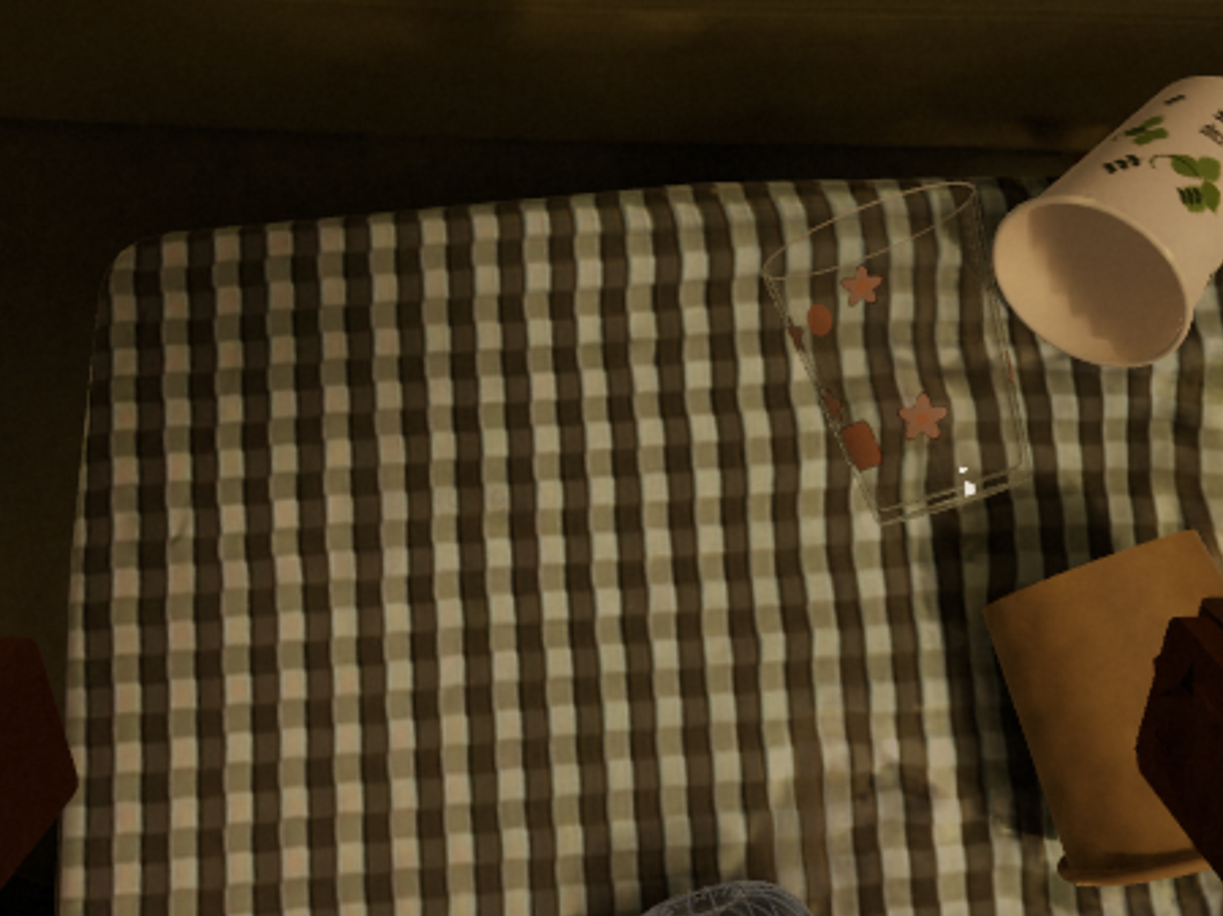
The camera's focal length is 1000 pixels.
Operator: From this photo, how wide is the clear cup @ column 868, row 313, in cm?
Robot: Roughly 6.3 centimetres.
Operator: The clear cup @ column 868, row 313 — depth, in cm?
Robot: Its depth is about 31.3 centimetres.
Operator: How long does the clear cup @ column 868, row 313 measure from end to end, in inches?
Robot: My estimate is 3.9 inches.
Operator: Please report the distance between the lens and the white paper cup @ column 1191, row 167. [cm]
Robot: About 32.3 centimetres.
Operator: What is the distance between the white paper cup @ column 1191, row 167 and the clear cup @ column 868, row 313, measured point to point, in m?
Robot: My estimate is 0.119 metres.
